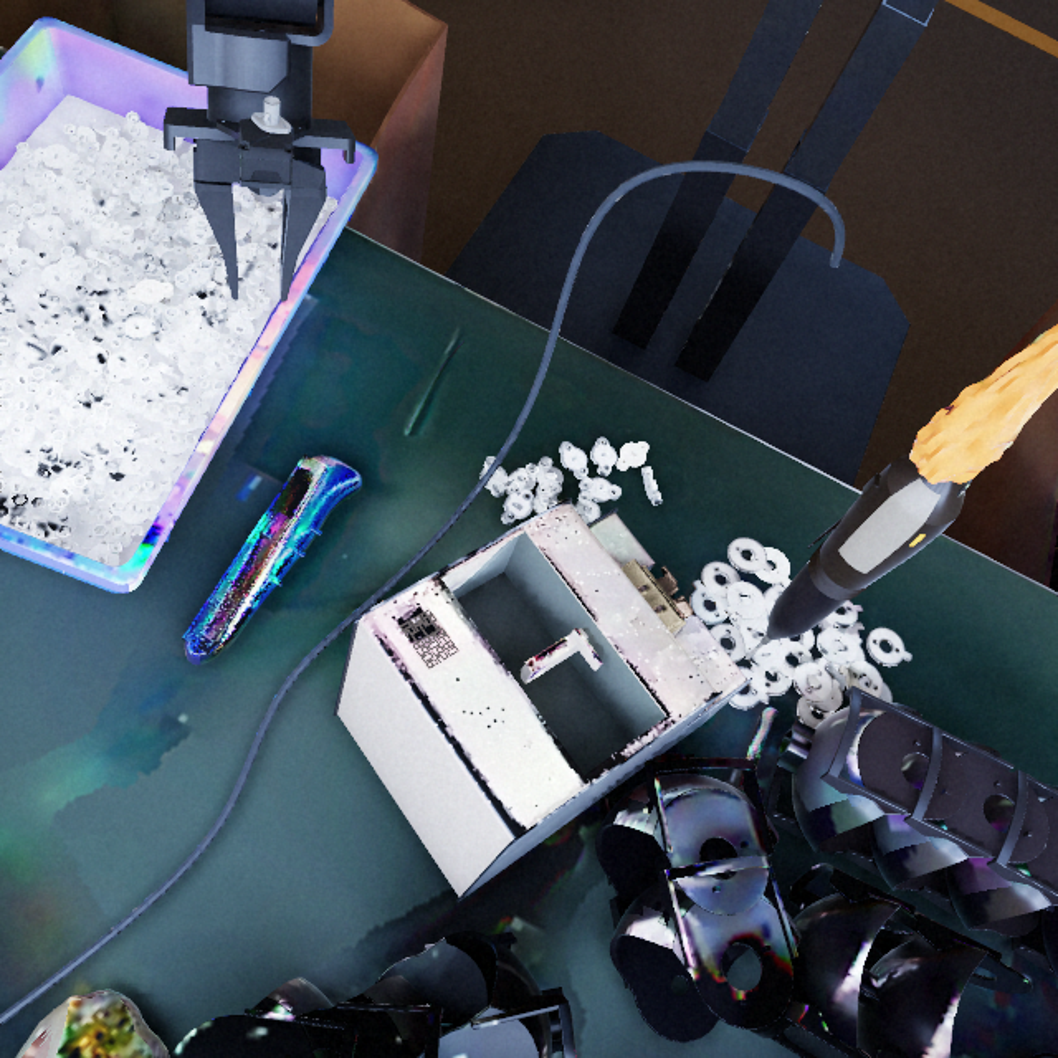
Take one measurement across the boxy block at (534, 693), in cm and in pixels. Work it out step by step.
True size ≈ 14.0 cm
Endpoints: (443, 567), (607, 793)
Size in pixels = sqrt((607 - 443)^2 + (793 - 567)^2) = 279 px
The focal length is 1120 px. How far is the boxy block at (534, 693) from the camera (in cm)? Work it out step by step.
Depth = focal length * true size / size in pixels = 1120 * 14.0 / 279 = 56.2 cm
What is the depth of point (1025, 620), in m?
0.787
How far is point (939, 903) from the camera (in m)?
0.660
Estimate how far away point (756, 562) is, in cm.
75.3
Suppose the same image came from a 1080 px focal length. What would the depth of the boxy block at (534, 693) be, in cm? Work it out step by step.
Depth = focal length * true size / size in pixels = 1080 * 14.0 / 279 = 54.2 cm
